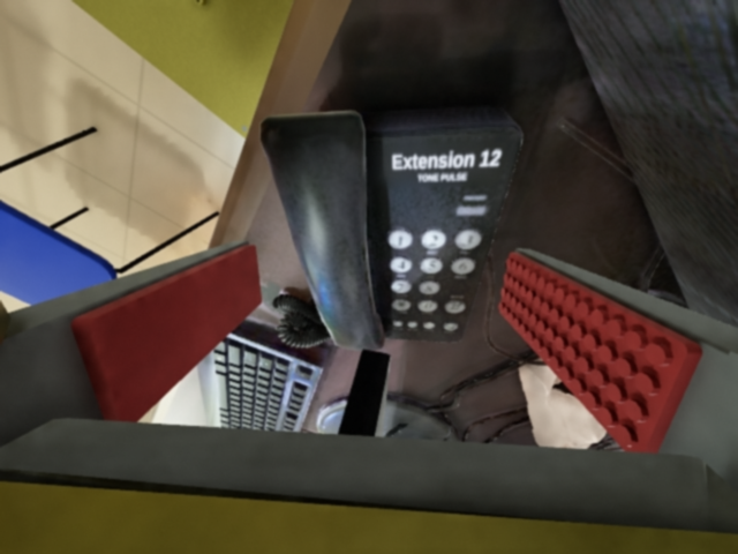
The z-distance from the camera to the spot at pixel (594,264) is 0.222 m.
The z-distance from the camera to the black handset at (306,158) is 0.131 m.
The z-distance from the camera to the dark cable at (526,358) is 0.288 m.
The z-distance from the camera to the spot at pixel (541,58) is 0.151 m.
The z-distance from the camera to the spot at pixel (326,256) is 0.163 m.
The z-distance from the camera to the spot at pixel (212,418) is 0.492 m.
